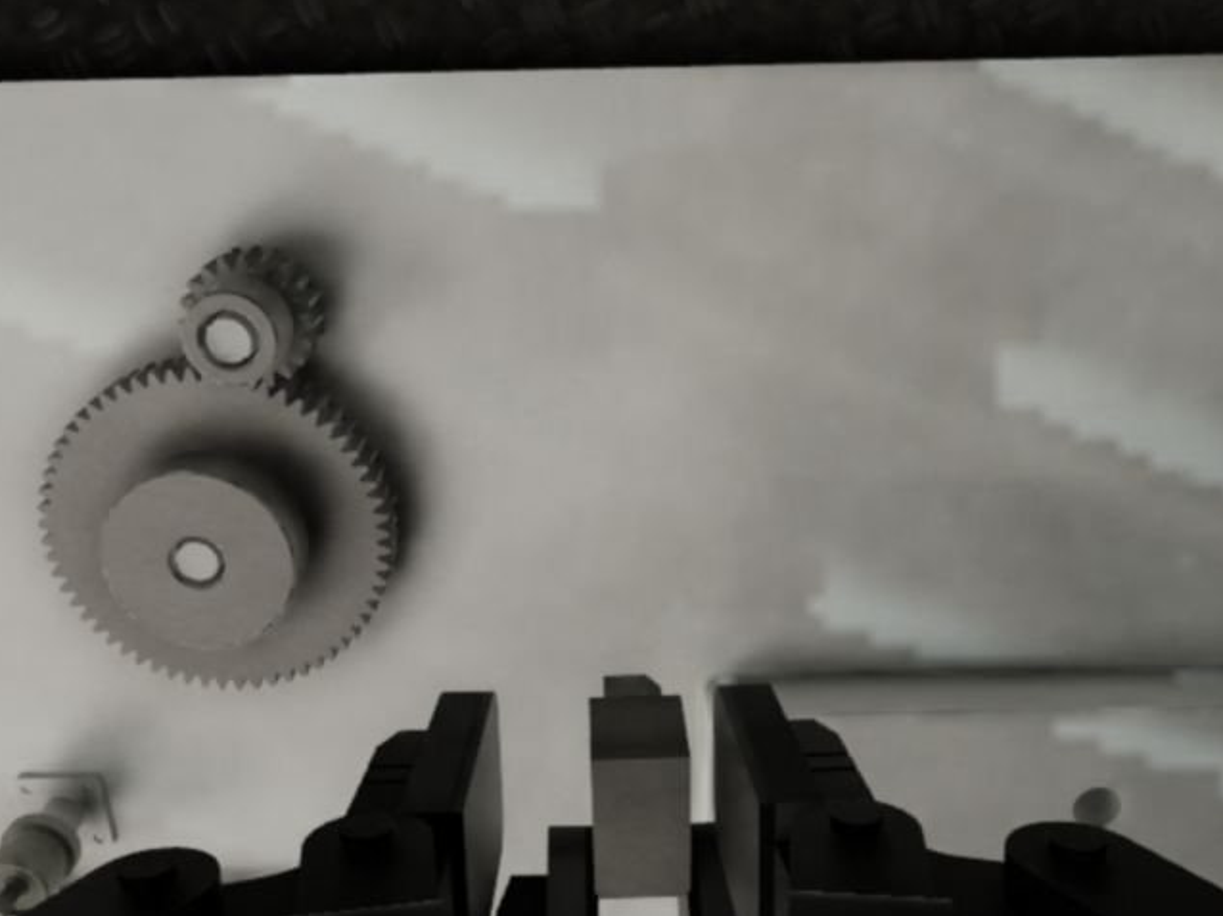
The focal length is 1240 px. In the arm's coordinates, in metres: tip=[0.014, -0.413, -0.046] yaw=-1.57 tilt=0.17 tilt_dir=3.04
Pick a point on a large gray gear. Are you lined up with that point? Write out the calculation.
Large gray gear: at (290, 480)
Where the gripper would land: (607, 675)
Error right in the picture ≈ -0.055 m
Error up in the picture ≈ 0.014 m
Picture right, in the arm's axes = (cos(yaw), sin(yaw)) = (cos(-1.57), sin(-1.57)) = (0.001, -1.000)
Picture up, in the arm's axes = (-sin(yaw), cos(yaw)) = (1.000, 0.001)
Move = error right · picture right + error up · picture up = -0.055 · (0.001, -1.000) + 0.014 · (1.000, 0.001) = (0.014, 0.055) m
Goal = tip + move = (0.014, -0.413) + (0.014, 0.055) = (0.028, -0.358) m
Length of the move = √(0.014² + 0.055²) = 0.057 m
Lined up (within 0.02 m)? 0.057 ≥ 0.02, so no
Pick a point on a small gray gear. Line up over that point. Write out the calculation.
Small gray gear: at (261, 296)
Where the gripper would land: (607, 675)
Error right in the picture ≈ -0.053 m
Error up in the picture ≈ 0.047 m
Picture right, in the arm's axes = (cos(yaw), sin(yaw)) = (cos(-1.57), sin(-1.57)) = (0.001, -1.000)
Picture up, in the arm's axes = (-sin(yaw), cos(yaw)) = (1.000, 0.001)
Move = error right · picture right + error up · picture up = -0.053 · (0.001, -1.000) + 0.047 · (1.000, 0.001) = (0.047, 0.053) m
Goal = tip + move = (0.014, -0.413) + (0.047, 0.053) = (0.061, -0.360) m
Length of the move = √(0.047² + 0.053²) = 0.071 m
Lined up before the move (within 0.02 m)? 0.071 ≥ 0.02, so no
